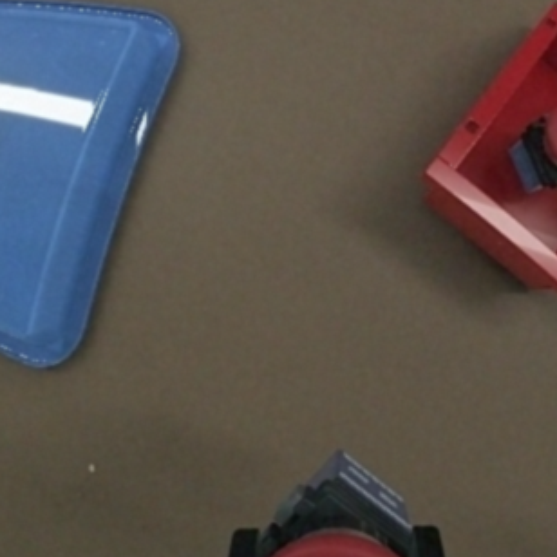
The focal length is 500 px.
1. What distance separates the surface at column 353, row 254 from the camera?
About 0.310m from the camera.
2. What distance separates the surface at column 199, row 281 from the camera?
About 0.320m from the camera.
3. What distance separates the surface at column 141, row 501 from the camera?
About 0.318m from the camera.
